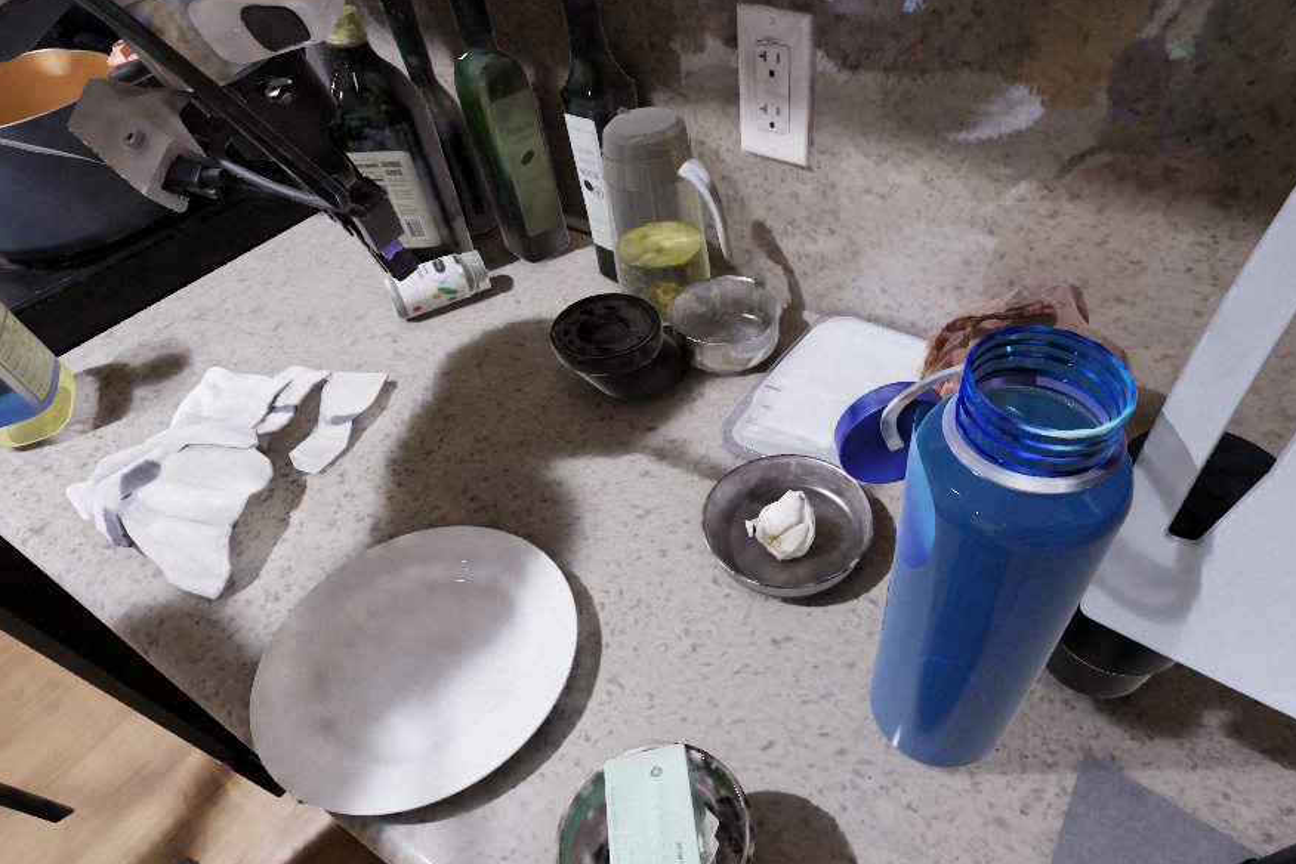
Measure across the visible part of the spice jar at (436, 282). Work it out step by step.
Physical span ≈ 8.8 cm
Opposite edges: (390, 300), (471, 270)
Apparent span = √((471 − 390)² + (300 − 270)²) = 86 px
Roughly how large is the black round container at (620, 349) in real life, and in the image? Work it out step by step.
Physical span ≈ 11.4 cm
Opposite edges: (586, 297), (644, 397)
Apparent span = √((644 − 586)² + (397 − 297)²) = 116 px
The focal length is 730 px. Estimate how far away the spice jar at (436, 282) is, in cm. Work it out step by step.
Depth = focal length × physical span / apparent span = 730 × 8.8 / 86 = 74.7 cm
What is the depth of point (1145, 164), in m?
0.508
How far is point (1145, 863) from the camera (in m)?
0.419
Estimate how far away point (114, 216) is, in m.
0.783
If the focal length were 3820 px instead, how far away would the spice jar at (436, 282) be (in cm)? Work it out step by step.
Depth = focal length × physical span / apparent span = 3820 × 8.8 / 86 = 390.9 cm
